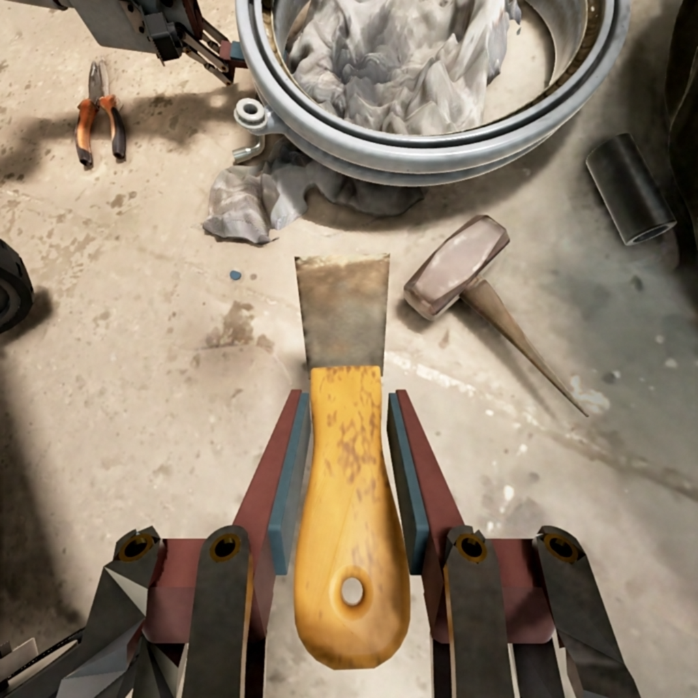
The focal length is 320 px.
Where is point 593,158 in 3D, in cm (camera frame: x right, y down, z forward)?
(22.2, -17.3, 28.7)

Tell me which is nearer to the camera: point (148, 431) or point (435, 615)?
point (435, 615)

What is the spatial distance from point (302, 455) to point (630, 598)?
0.312 meters

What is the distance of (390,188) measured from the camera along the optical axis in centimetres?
31.7

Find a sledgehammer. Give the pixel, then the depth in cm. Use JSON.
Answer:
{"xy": [460, 257], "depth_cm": 27.2}

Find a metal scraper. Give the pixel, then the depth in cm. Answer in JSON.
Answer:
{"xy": [345, 416], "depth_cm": 12.7}

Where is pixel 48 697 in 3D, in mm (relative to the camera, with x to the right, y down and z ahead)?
(-171, 198, 180)

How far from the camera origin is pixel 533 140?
0.852 ft

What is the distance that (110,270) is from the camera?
377 mm

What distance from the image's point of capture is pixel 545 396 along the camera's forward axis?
0.916 ft

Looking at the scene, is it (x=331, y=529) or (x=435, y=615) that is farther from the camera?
(x=331, y=529)

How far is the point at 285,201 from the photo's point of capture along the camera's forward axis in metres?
0.341

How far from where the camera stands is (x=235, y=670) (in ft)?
0.158

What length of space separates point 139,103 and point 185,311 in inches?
11.83

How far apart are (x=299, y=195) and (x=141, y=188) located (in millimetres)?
212

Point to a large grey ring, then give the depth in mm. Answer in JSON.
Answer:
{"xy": [484, 150], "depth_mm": 253}

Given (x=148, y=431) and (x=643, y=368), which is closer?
(x=643, y=368)

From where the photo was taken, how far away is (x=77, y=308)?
375mm

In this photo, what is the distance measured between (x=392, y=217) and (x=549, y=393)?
8.92 inches

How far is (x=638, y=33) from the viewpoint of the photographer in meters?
0.321

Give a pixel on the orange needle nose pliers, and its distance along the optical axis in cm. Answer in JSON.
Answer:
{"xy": [90, 106], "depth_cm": 41.1}
